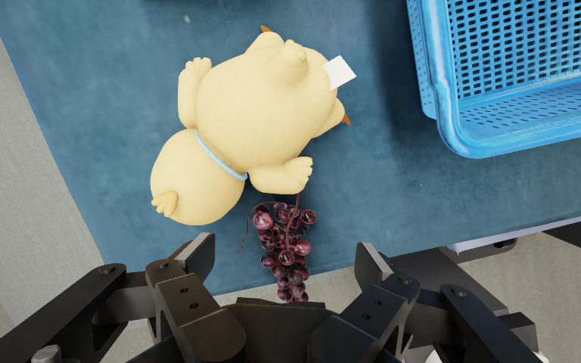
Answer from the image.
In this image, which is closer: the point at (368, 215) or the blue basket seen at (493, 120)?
The blue basket seen at (493, 120), by the look of it.
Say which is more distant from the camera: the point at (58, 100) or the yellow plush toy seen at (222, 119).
That would be the point at (58, 100).
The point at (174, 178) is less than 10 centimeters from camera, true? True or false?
False
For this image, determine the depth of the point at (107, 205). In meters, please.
0.332 meters, roughly.
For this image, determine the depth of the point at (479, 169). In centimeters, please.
It's roughly 30.0 centimeters from the lens.
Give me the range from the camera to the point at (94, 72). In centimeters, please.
Roughly 29.8 centimeters from the viewpoint.
